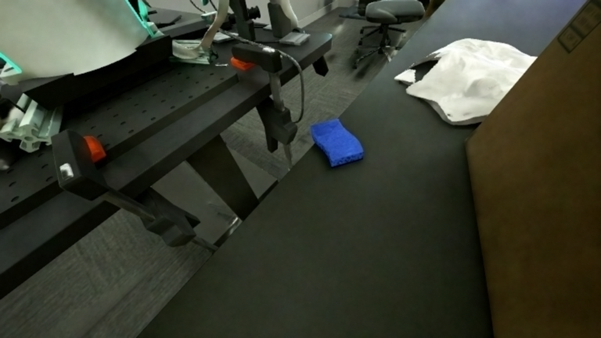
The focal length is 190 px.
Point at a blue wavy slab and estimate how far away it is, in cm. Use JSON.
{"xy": [342, 146], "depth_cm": 35.0}
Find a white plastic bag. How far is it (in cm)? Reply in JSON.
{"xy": [491, 70], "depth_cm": 38.8}
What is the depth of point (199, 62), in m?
0.29
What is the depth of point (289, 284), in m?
0.24
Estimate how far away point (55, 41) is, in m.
0.20
